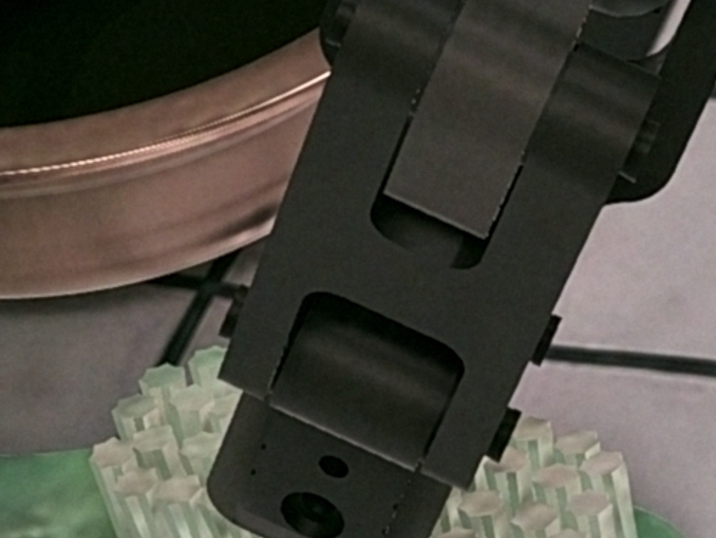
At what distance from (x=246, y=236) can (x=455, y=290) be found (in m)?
0.178

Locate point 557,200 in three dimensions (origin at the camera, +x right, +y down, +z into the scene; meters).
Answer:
(0.016, -0.005, 0.391)

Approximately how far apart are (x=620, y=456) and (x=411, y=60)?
0.162m

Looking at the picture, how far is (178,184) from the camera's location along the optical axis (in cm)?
57.1

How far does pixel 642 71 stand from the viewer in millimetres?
390

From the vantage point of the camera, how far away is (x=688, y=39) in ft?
1.407

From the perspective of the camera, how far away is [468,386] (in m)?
0.416

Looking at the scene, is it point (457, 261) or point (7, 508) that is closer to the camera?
point (457, 261)

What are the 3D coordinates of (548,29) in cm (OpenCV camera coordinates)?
(1.5, -1.9, 39.0)

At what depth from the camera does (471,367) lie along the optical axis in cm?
41.4

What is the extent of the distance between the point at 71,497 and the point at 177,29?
7.5 centimetres

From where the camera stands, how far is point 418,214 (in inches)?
15.98

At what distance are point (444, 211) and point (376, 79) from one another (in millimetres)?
15

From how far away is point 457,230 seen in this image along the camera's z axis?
40.6 cm

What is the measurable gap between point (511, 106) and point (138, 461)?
0.173 m

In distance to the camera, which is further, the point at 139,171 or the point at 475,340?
the point at 139,171

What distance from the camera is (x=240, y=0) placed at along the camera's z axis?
2.021 ft

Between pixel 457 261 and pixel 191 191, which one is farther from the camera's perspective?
pixel 191 191

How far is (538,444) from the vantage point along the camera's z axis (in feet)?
1.790

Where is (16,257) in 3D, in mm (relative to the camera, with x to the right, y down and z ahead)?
(-40, -1, 575)
